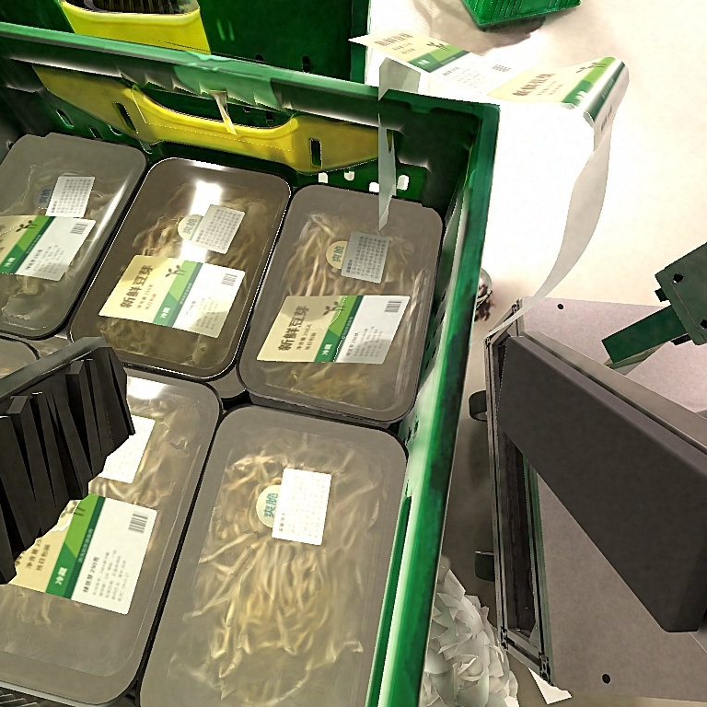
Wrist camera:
- sideways move to the white label strip at pixel (593, 187): right by 0.180 metres
- jaw tip to pixel (253, 21) distance: 0.398 metres
- the white label strip at pixel (593, 187) depth along approach from the fingertips: 0.215 metres
- fingers to pixel (42, 550) forward along the tool axis: 0.120 metres
- pixel (615, 349) fingertip range: 0.314 metres
